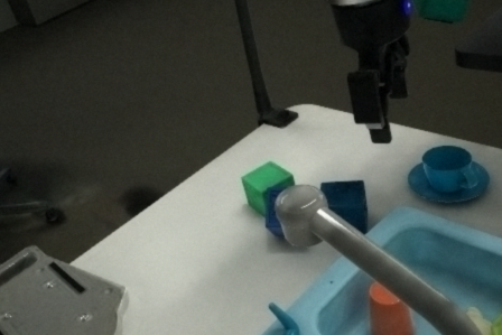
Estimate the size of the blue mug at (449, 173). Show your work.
True size ~ 6.4 cm
Opposite edges: (443, 145), (454, 191)
Size in pixels = sqrt((454 - 443)**2 + (191 - 145)**2) = 47 px
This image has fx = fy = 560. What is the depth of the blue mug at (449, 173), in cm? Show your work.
Distance from the camera = focal length * true size / size in pixels = 560 * 6.4 / 47 = 76.3 cm
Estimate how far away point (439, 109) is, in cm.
221.6
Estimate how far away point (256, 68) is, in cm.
98.6
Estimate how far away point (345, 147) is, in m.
0.881
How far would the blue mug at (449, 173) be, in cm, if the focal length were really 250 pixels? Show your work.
Distance from the camera = focal length * true size / size in pixels = 250 * 6.4 / 47 = 34.0 cm
